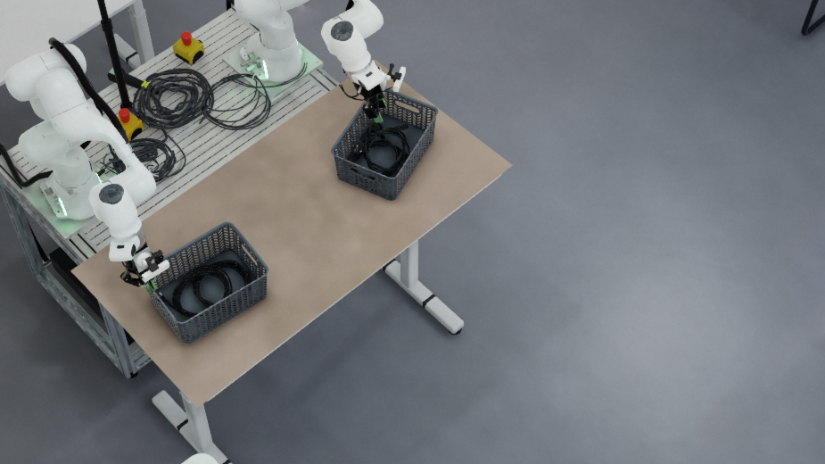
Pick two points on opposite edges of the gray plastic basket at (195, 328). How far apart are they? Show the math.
True size ~ 31.9 cm
Opposite edges: (158, 311), (256, 252)
Size in the image = sqrt((256 - 158)**2 + (311 - 252)**2) = 114 px
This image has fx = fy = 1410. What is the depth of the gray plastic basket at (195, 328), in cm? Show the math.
Depth = focal length * true size / size in the image = 1410 * 31.9 / 114 = 394.6 cm
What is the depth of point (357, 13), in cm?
407.7
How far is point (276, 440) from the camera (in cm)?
476.7
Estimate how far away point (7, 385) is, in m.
4.92
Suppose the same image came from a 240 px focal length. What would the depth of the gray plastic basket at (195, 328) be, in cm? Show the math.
Depth = focal length * true size / size in the image = 240 * 31.9 / 114 = 67.2 cm
